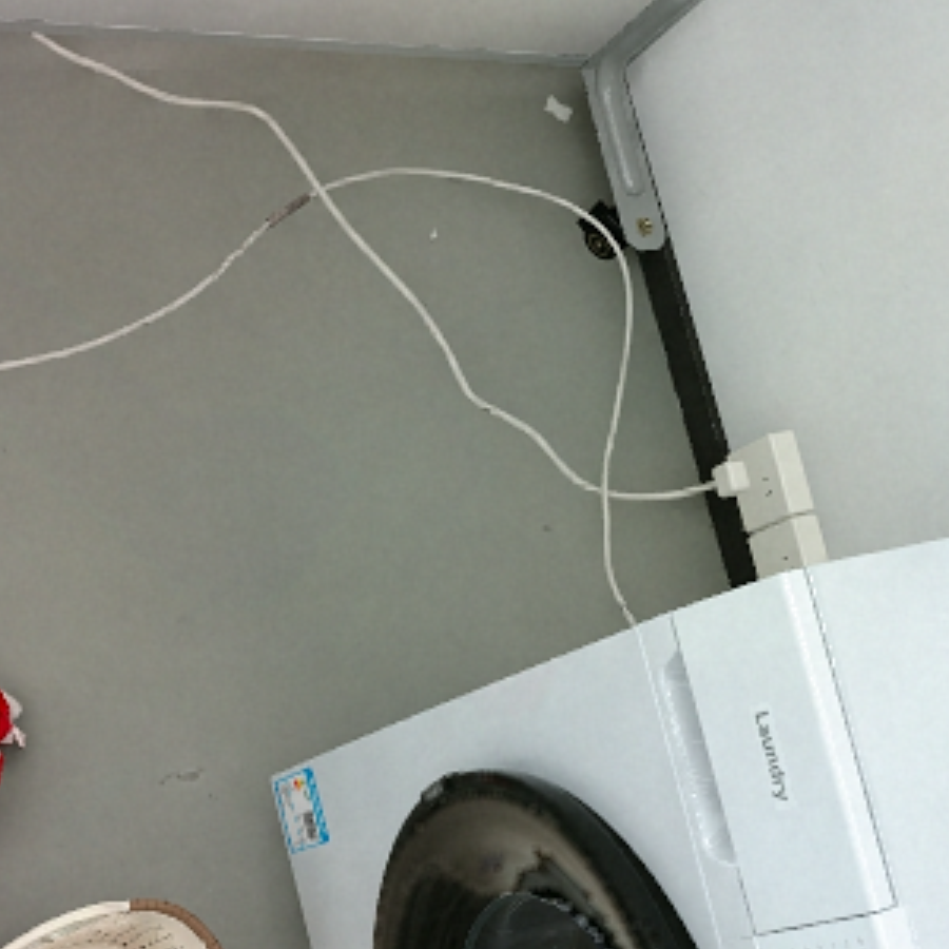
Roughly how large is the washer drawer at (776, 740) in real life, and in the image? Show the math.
True size ≈ 20.0 cm
Edges: (736, 589), (825, 919)
Size in the image = √((825 − 736)² + (919 − 589)²) = 342 px
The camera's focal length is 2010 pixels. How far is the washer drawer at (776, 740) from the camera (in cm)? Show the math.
Distance from the camera = focal length × true size / size in the image = 2010 × 20.0 / 342 = 117.5 cm
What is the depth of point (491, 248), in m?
2.112
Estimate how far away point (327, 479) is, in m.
1.955
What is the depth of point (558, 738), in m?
1.356
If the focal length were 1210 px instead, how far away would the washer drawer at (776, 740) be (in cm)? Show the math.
Distance from the camera = focal length × true size / size in the image = 1210 × 20.0 / 342 = 70.8 cm
